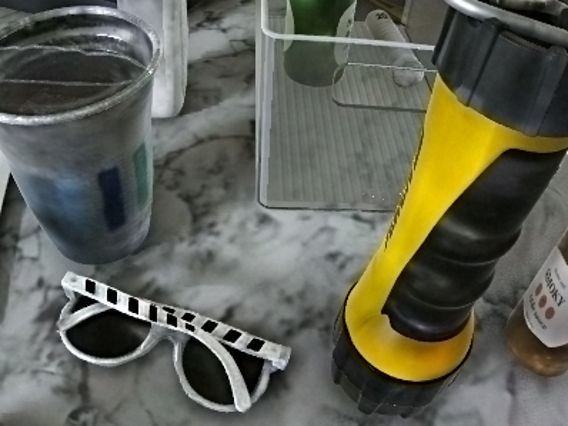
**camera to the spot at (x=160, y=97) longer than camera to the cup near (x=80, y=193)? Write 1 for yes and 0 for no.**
1

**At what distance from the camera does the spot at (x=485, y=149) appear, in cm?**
14.9

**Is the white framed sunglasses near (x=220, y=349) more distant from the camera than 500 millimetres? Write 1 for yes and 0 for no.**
0

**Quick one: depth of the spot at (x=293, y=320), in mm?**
298

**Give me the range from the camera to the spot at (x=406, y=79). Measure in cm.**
43.9

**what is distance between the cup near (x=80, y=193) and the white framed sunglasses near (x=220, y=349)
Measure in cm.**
10.0

